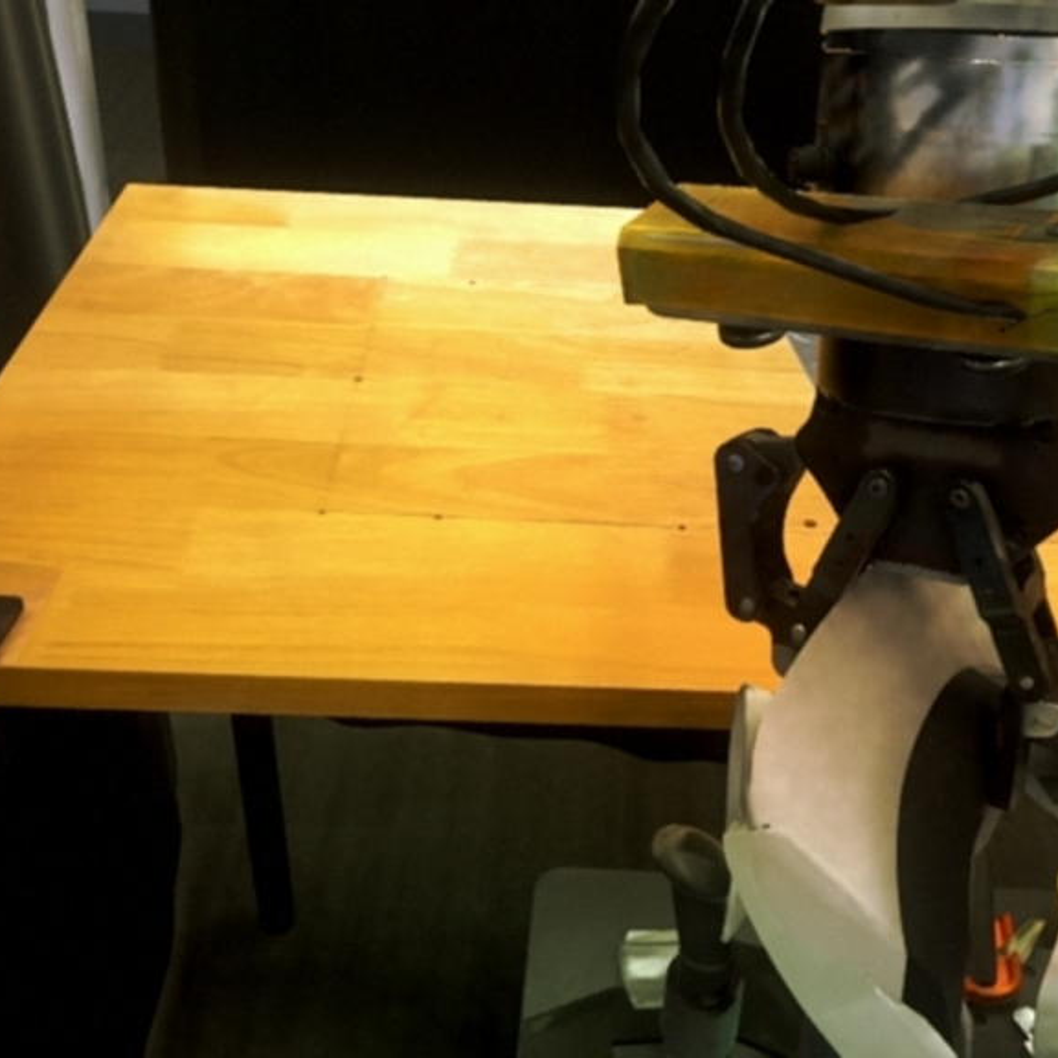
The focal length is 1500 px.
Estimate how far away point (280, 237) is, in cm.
116.8
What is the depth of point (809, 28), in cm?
138.9
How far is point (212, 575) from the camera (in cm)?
82.6
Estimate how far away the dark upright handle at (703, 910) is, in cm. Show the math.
True size ≈ 7.4 cm
Opposite edges: (690, 826), (719, 1002)
Size in the image = √((719 - 690)² + (1002 - 826)²) = 178 px
Depth = focal length × true size / size in the image = 1500 × 7.4 / 178 = 62.4 cm
